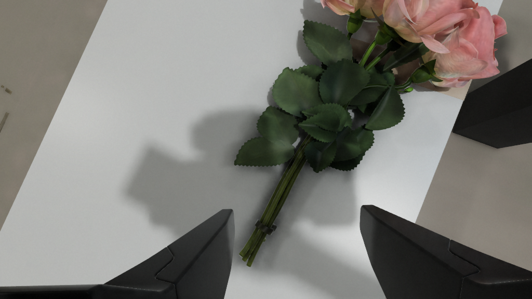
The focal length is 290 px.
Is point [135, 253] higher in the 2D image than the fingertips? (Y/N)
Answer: N
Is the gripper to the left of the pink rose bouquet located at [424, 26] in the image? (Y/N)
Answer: Y
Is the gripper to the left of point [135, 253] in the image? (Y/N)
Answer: N
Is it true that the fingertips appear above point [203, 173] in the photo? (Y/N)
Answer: N
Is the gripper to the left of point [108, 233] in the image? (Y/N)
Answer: N
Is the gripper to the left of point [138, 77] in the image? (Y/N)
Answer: N
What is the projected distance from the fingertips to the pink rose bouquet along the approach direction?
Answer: 13.2 centimetres
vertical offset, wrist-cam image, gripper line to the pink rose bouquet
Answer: 8.2 centimetres up
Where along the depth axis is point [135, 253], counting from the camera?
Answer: 30.2 centimetres
